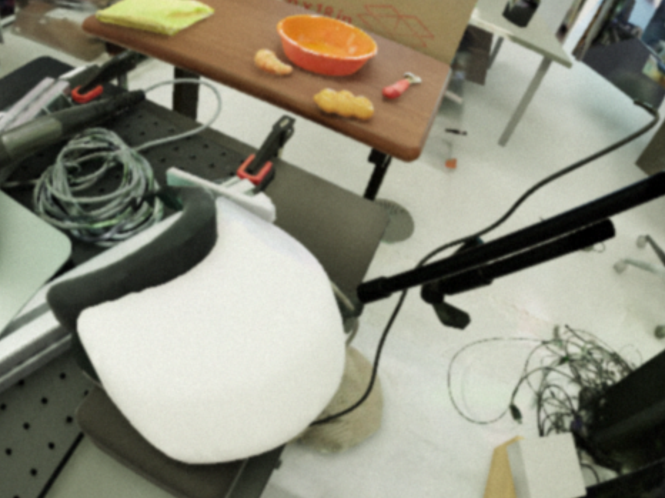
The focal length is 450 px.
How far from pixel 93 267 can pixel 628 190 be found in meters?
0.387

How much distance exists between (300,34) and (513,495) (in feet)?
3.626

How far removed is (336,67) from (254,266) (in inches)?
17.91

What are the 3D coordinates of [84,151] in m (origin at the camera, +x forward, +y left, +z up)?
(0.443, 0.281, 0.105)

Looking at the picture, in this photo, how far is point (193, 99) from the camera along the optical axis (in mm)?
1010

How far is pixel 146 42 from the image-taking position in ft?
1.933

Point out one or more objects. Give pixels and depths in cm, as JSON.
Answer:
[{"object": "orange bowl", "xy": [337, 37], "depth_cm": 70.3}, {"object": "coiled grey cable", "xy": [60, 181], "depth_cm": 38.0}, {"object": "stacked boxes", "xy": [513, 485], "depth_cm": 93.1}]

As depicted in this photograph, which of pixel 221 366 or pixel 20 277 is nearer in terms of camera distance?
pixel 221 366

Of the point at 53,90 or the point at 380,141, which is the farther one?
the point at 380,141

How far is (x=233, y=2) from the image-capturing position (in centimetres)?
75.3

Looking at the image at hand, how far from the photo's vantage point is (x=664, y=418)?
86.4cm

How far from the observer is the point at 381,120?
1.919 ft

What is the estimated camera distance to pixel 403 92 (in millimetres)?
648

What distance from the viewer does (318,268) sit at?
0.279 metres

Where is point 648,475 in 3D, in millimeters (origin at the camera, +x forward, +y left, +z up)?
(701, -665, -502)

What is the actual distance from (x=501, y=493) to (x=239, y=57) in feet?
3.609

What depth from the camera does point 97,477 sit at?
26.5 cm
